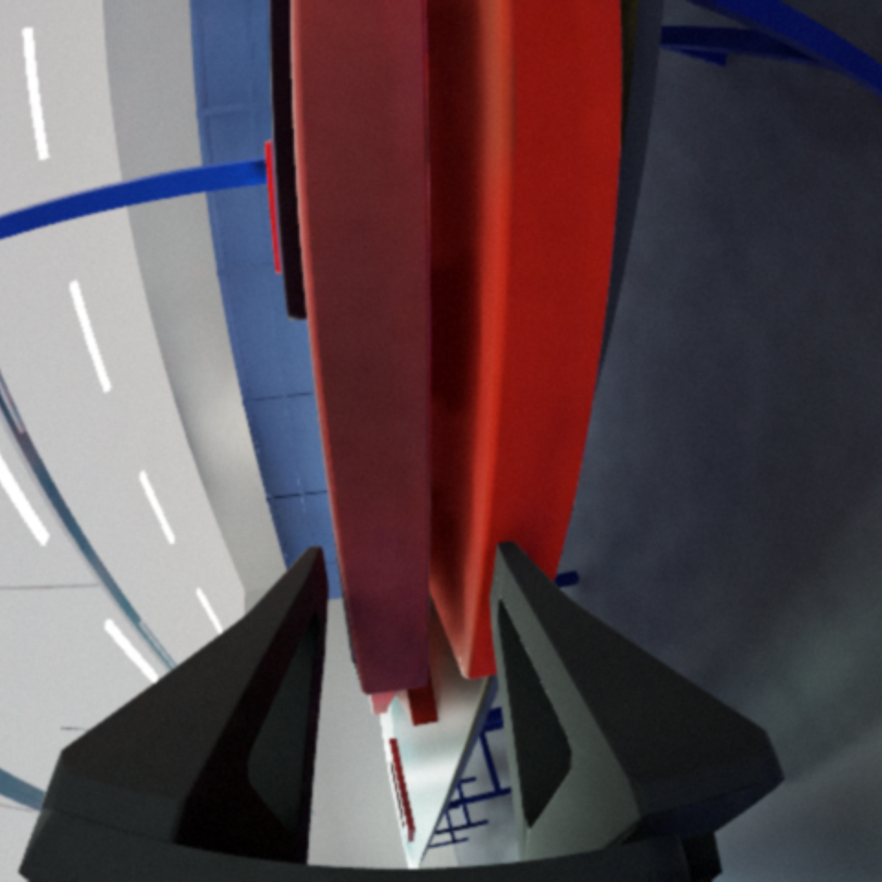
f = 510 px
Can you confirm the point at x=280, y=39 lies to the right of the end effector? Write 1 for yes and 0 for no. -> 0
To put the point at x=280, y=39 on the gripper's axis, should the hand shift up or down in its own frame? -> Up.
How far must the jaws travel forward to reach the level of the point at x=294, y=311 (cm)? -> ~7.9 centimeters.
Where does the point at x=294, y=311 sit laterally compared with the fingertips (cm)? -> 3.7 centimeters left.
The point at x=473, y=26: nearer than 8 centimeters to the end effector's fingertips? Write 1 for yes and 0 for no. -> 0
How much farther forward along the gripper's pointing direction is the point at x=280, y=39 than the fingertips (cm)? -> ~8.4 centimeters.
